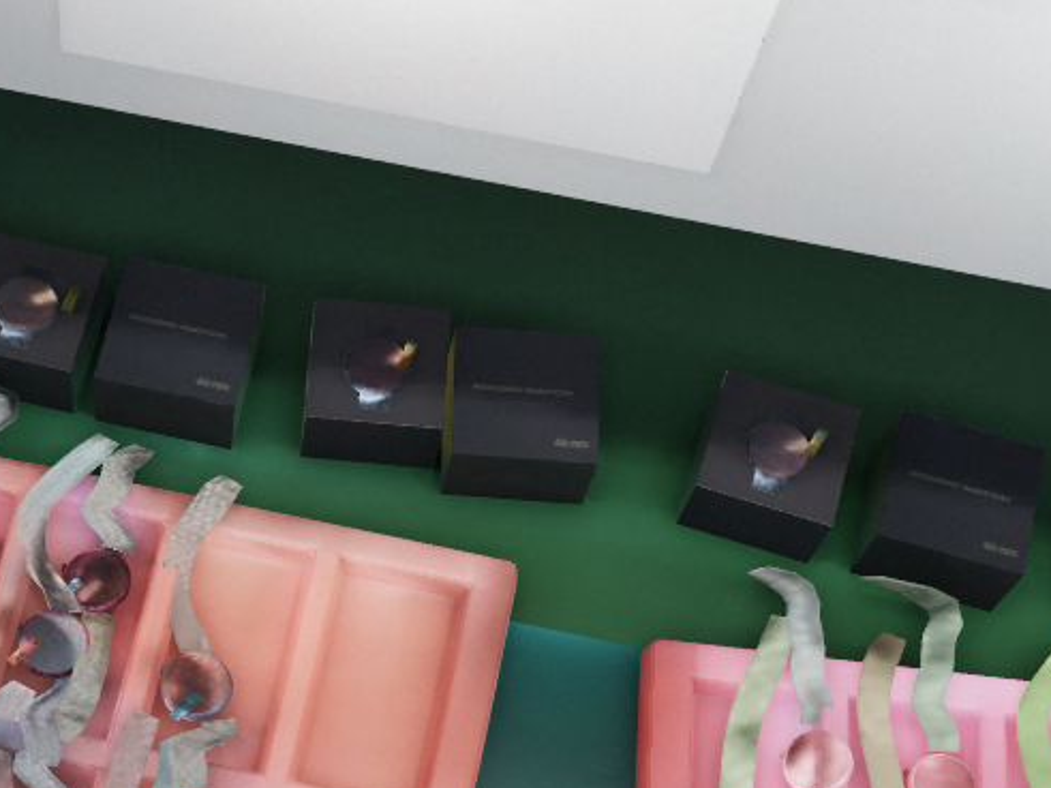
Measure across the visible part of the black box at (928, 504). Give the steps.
Physical size ≈ 11.0 cm
Endpoints: (867, 488), (1031, 533)
Size in the image = √((1031 − 867)² + (533 − 488)²) = 170 px
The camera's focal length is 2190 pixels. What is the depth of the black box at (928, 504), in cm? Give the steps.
Depth = focal length × physical size ÷ size in the image = 2190 × 11.0 ÷ 170 = 141.7 cm
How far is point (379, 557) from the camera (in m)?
1.41
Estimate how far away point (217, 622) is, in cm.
141.6
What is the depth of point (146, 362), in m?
1.43
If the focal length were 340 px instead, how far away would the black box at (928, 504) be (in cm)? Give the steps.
Depth = focal length × physical size ÷ size in the image = 340 × 11.0 ÷ 170 = 22.0 cm
